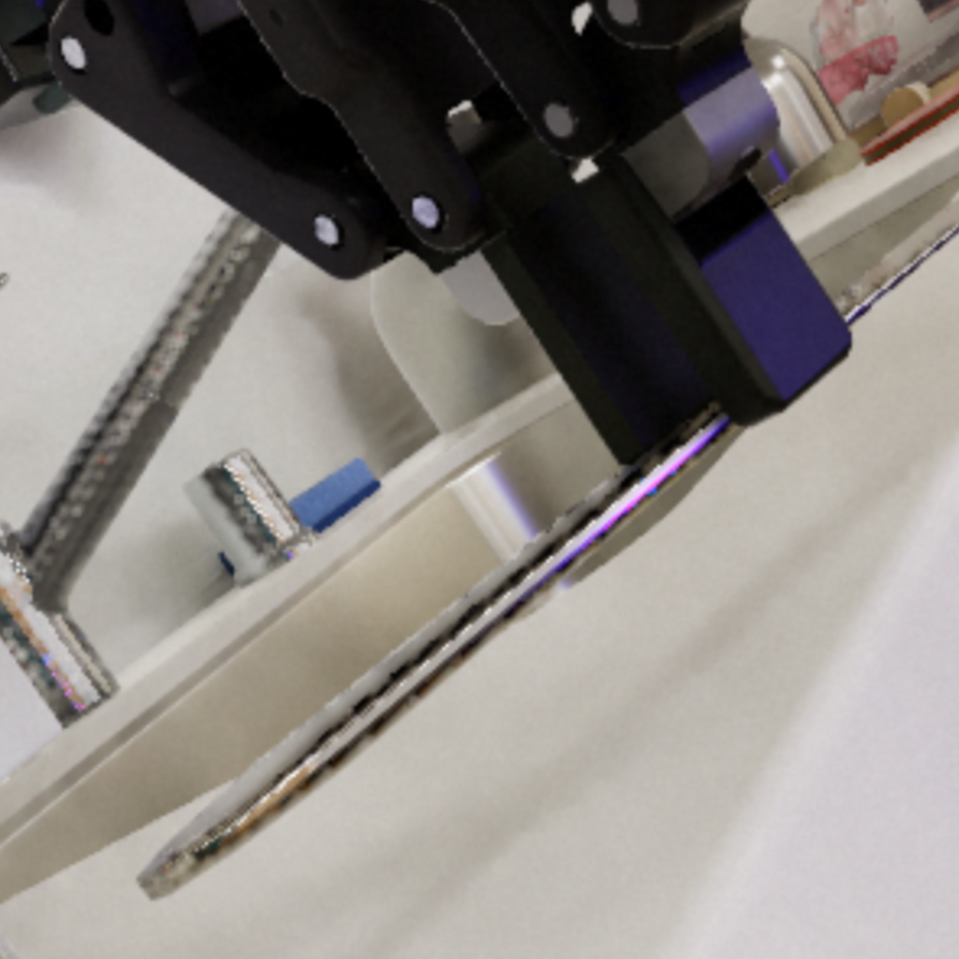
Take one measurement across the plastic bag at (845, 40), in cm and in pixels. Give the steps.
Physical span ~ 7.9 cm
Endpoints: (812, 48), (893, 31)
Apparent span = sqrt((893 - 812)**2 + (48 - 31)**2) = 83 px
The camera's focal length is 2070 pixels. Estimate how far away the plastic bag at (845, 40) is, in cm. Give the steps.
Depth = focal length * physical span / apparent span = 2070 * 7.9 / 83 = 197.0 cm
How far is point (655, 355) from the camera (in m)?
0.28
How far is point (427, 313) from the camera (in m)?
1.31
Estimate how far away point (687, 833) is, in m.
0.24
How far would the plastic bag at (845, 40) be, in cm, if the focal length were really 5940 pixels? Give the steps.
Depth = focal length * physical span / apparent span = 5940 * 7.9 / 83 = 565.4 cm
